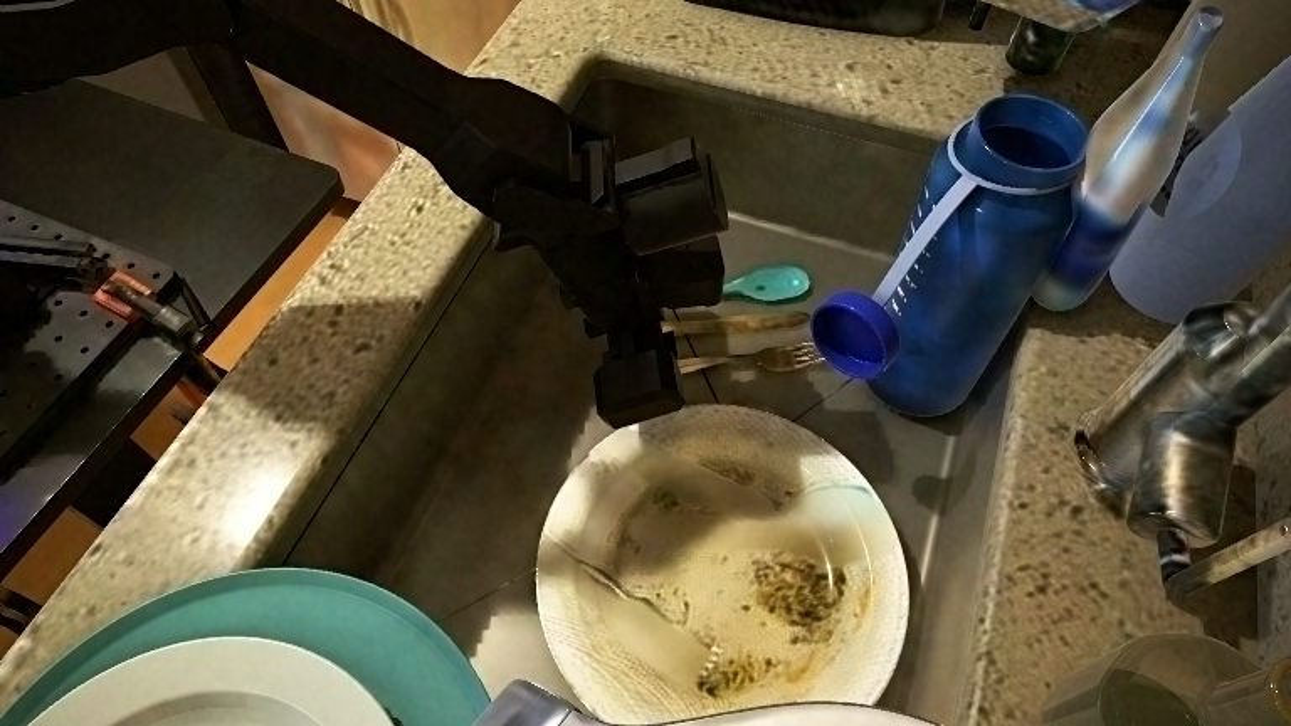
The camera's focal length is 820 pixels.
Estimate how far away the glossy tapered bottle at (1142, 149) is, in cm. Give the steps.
Physical span ≈ 18.5 cm
Edge pixels: (1040, 305), (1220, 31)
Apparent span = √((1220 − 1040)² + (305 − 31)²) = 328 px
Depth = focal length × physical span / apparent span = 820 × 18.5 / 328 = 46.2 cm
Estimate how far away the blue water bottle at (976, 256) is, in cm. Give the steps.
Physical span ≈ 9.0 cm
Edge pixels: (907, 226), (1034, 282)
Apparent span = √((1034 − 907)² + (282 − 226)²) = 139 px
Depth = focal length × physical span / apparent span = 820 × 9.0 / 139 = 53.1 cm
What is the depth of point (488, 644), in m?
0.599
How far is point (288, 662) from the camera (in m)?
0.407
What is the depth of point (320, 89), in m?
0.426
